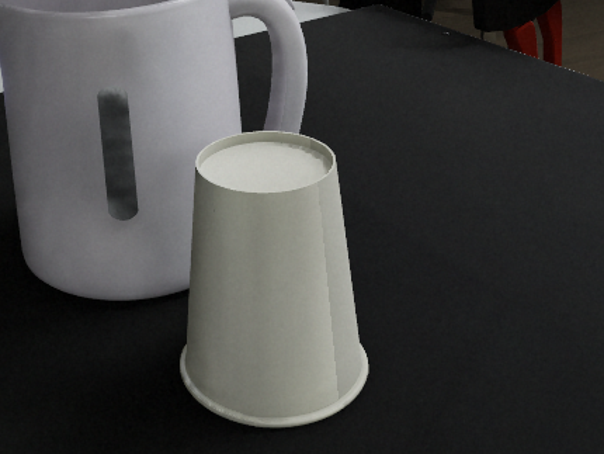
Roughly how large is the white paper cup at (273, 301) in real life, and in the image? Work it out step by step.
Physical size ≈ 12.8 cm
Edge pixels: (273, 131), (273, 426)
Size in pixels = 426 - 131 = 295 px
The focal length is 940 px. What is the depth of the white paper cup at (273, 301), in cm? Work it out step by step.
Distance from the camera = focal length × physical size / size in pixels = 940 × 12.8 / 295 = 40.8 cm
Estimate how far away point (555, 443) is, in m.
0.38
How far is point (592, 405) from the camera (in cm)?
40.0
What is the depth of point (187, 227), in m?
0.48
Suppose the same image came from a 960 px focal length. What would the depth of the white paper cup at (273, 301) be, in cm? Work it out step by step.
Distance from the camera = focal length × physical size / size in pixels = 960 × 12.8 / 295 = 41.7 cm
